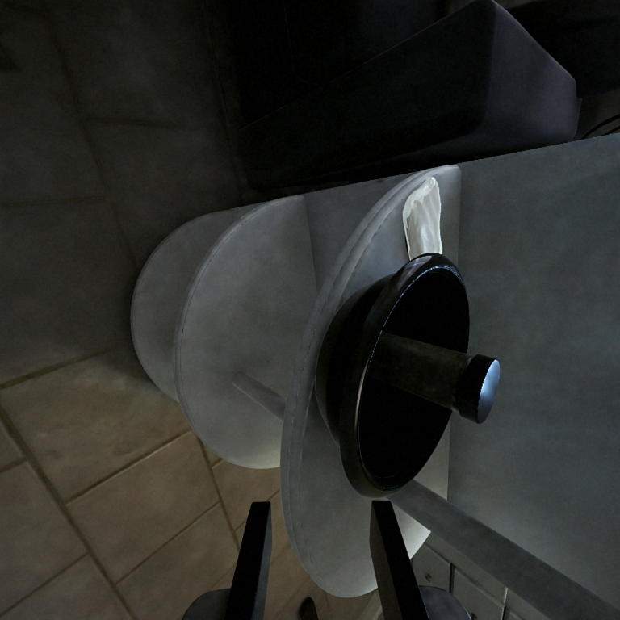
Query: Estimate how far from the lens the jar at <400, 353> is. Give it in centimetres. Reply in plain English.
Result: In this image, the depth of the jar at <400, 353> is roughly 21.3 cm.
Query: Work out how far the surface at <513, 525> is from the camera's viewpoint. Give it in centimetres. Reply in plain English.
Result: The distance from the camera to the surface at <513, 525> comes out to 41.5 cm.
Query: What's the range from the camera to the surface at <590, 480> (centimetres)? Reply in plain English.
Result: The estimated depth of the surface at <590, 480> from the camera is 32.3 cm.
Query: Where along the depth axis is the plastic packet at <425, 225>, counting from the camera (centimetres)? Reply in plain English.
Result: The estimated depth of the plastic packet at <425, 225> from the camera is 25.3 cm.
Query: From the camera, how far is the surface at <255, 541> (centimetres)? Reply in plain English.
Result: The surface at <255, 541> lies at roughly 8.9 cm from the camera.
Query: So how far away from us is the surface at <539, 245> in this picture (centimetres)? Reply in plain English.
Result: In this image, the depth of the surface at <539, 245> is roughly 28.8 cm.
